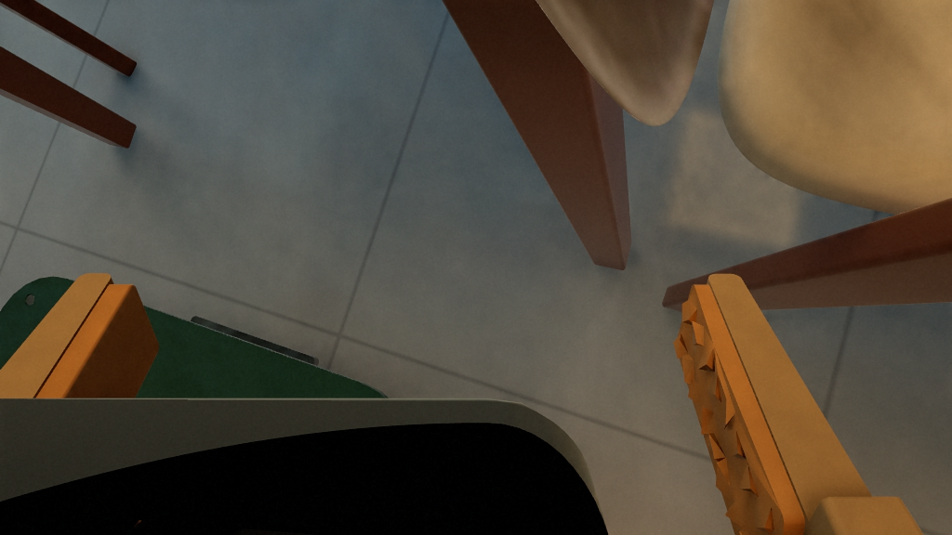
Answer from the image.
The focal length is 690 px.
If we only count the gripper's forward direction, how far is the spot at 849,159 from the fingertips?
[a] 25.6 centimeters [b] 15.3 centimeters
[a] 25.6 centimeters

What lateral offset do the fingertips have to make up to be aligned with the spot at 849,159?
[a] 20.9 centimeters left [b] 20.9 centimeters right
[b] 20.9 centimeters right

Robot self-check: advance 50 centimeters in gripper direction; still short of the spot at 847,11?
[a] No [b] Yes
[a] No

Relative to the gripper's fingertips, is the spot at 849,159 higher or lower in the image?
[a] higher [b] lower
[a] higher

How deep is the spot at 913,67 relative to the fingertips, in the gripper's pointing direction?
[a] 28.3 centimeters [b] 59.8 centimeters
[a] 28.3 centimeters

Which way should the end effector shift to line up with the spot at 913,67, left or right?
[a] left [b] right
[b] right

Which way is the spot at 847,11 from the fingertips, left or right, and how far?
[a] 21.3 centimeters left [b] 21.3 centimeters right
[b] 21.3 centimeters right

